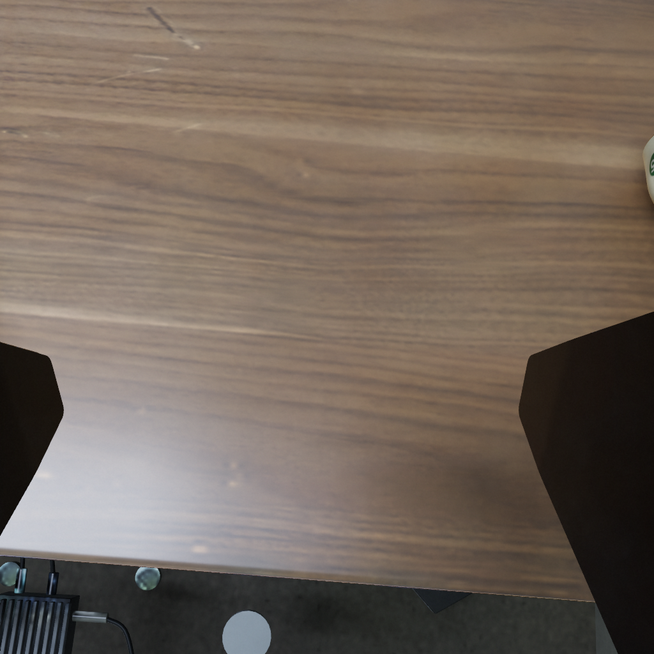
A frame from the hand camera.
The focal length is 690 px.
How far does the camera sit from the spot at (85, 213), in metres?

0.346

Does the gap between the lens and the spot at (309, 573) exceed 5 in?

yep

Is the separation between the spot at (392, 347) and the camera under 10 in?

nope

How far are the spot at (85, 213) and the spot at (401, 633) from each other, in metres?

0.968

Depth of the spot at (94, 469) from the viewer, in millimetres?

314

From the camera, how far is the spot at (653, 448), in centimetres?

6.9

